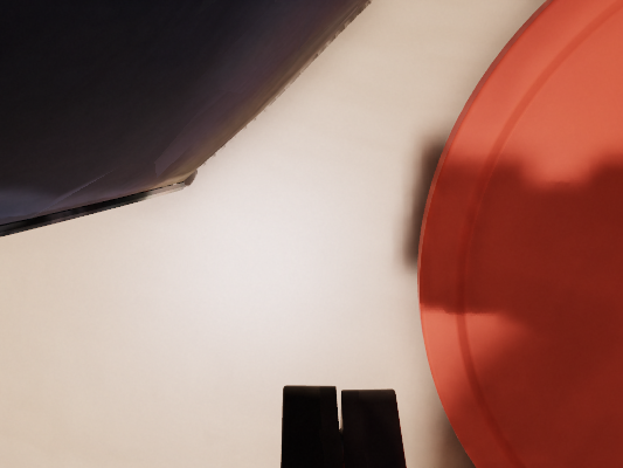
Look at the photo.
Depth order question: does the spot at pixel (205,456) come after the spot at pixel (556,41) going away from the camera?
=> yes
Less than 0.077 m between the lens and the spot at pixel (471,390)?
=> no
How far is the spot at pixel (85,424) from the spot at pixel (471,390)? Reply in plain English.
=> Going straight from the spot at pixel (85,424) to the spot at pixel (471,390) covers 0.109 m.
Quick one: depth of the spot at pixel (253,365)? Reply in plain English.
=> Measured from the camera, the spot at pixel (253,365) is 0.149 m away.
